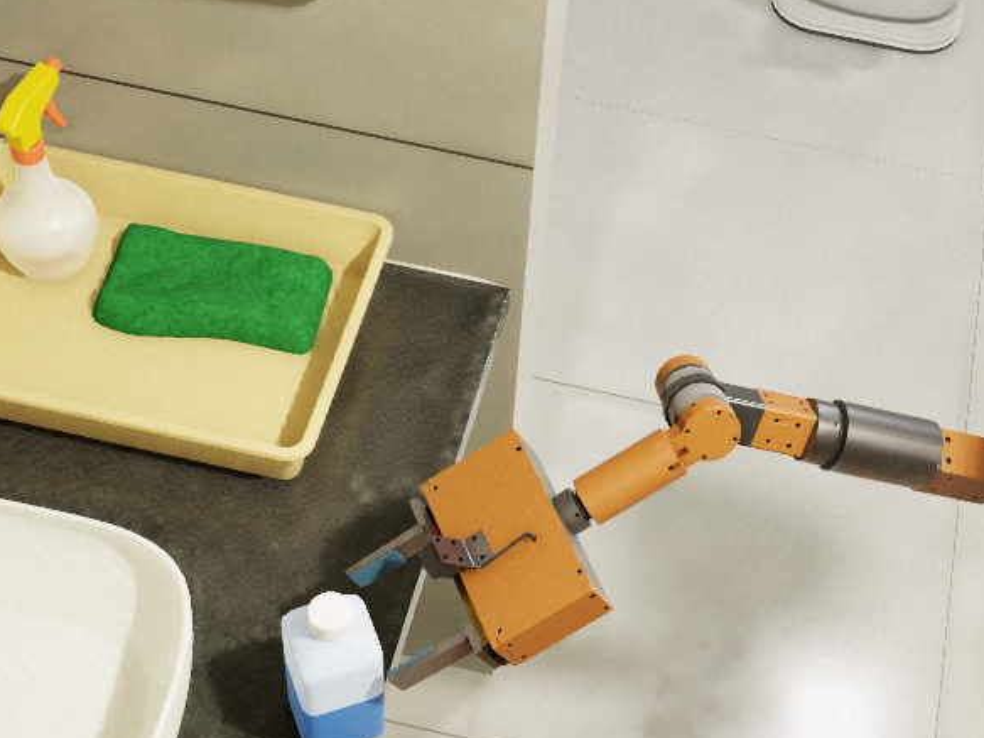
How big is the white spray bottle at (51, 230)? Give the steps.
Physical size ≈ 9.6 cm
Edge pixels: (4, 190), (86, 259)
Size in pixels = √((86 - 4)² + (259 - 190)²) = 107 px
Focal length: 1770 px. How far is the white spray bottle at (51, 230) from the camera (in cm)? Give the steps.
Distance = focal length × physical size / size in pixels = 1770 × 9.6 / 107 = 158.8 cm
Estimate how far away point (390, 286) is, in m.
1.724
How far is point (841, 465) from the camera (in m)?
1.386
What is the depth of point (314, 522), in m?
1.555
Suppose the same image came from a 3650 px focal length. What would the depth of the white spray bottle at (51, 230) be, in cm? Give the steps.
Distance = focal length × physical size / size in pixels = 3650 × 9.6 / 107 = 327.5 cm
